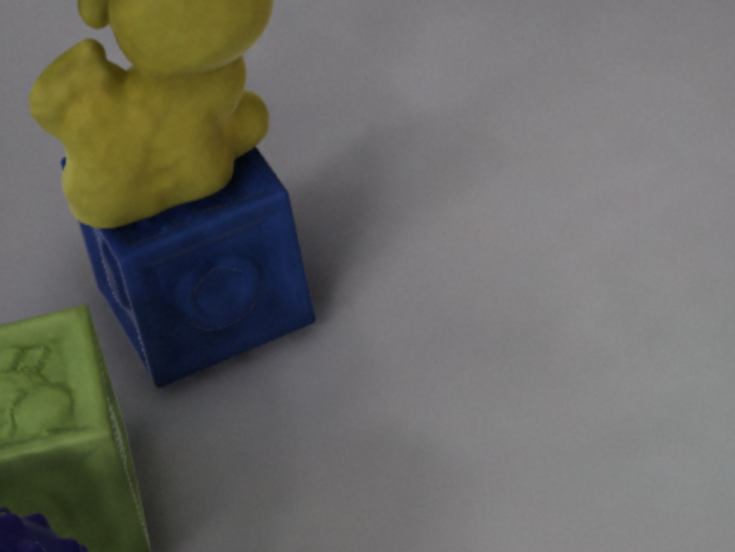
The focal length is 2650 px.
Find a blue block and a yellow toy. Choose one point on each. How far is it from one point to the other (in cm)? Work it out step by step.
Blue block: pixel (227, 300), depth ≈ 78.8 cm
Yellow toy: pixel (170, 156), depth ≈ 76.0 cm
Offset across the image ≈ 4.3 cm
Depth offset = 78.8 − 76.0 = 2.8 cm
Total distance = √(offset across the image² + depth offset²) = √(4.3² + 2.8²) = 5.1 cm
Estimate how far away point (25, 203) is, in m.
0.86
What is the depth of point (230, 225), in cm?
76.8
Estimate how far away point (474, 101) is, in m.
0.88
